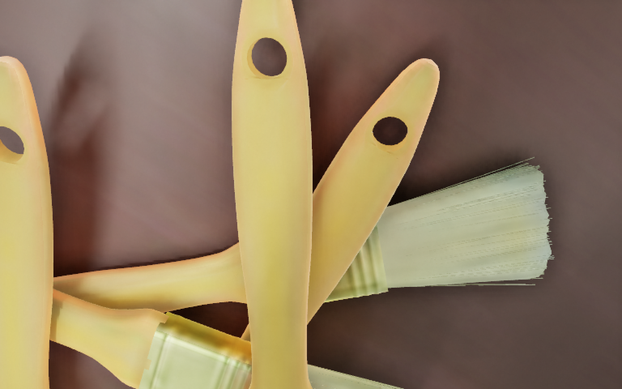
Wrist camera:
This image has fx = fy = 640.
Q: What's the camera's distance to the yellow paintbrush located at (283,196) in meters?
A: 0.128 metres.
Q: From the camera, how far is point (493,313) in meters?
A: 0.176 metres.
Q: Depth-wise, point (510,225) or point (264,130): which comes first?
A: Point (264,130).
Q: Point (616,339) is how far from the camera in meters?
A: 0.179 metres.
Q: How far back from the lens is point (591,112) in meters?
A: 0.156 metres.
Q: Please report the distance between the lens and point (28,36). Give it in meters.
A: 0.147 metres.
